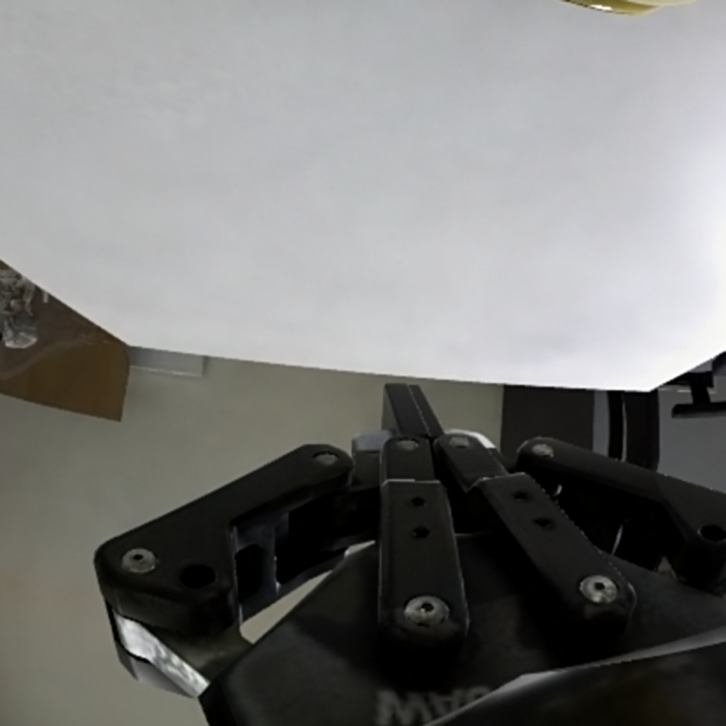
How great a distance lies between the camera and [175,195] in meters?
0.35

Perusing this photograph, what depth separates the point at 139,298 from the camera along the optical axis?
585 mm

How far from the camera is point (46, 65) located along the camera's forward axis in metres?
0.22

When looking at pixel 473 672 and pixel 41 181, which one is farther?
pixel 41 181

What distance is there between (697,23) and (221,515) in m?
0.23

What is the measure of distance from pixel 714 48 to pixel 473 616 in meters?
0.22

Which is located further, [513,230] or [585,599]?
[513,230]

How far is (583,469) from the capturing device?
114 mm

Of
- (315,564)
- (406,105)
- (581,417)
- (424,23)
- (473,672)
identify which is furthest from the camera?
(581,417)

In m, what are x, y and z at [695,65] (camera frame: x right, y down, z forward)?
(0.142, -0.117, 0.183)

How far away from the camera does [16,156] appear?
306 millimetres

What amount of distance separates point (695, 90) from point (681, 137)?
0.117 feet

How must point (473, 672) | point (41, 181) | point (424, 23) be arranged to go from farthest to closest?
point (41, 181)
point (424, 23)
point (473, 672)

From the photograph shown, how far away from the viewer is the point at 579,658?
68mm

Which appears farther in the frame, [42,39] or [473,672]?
[42,39]

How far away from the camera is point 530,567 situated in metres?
0.08

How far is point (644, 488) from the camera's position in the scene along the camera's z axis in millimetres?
106

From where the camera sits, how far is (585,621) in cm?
6.9

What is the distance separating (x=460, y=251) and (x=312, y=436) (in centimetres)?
153.5

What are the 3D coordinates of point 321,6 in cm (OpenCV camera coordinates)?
(-1.4, -13.4, 18.3)

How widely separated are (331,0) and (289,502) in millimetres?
178

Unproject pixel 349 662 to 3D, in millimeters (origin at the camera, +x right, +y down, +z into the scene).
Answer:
(-1, 40, 69)

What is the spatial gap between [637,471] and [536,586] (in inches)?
1.86
